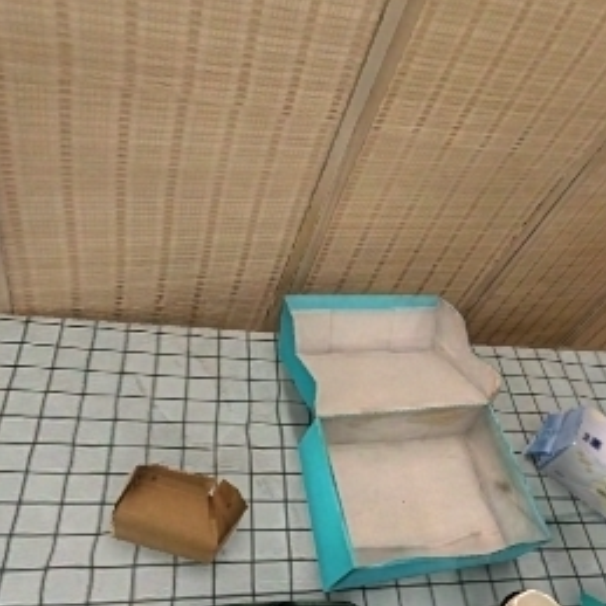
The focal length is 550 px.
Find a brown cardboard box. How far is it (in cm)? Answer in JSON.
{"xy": [171, 501], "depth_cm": 60.9}
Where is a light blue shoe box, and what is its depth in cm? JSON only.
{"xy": [448, 448], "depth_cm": 85.7}
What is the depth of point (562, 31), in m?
0.721
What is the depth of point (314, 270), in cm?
98.2
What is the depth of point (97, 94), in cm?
60.8
